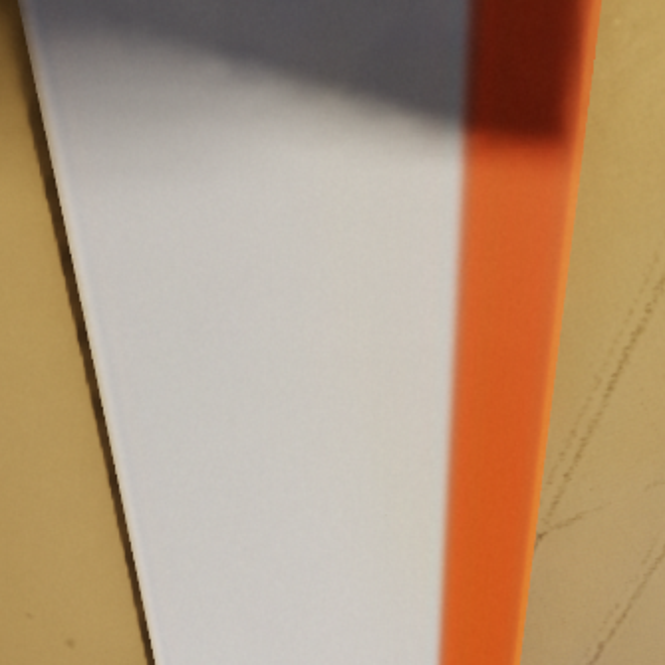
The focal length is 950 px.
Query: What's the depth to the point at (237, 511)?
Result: It's roughly 0.134 m from the lens.
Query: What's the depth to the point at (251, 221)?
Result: It's roughly 0.110 m from the lens.
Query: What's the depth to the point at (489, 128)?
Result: It's roughly 0.104 m from the lens.
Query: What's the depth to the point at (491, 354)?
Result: It's roughly 0.119 m from the lens.
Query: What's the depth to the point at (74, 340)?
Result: It's roughly 0.124 m from the lens.
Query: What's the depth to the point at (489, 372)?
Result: It's roughly 0.121 m from the lens.
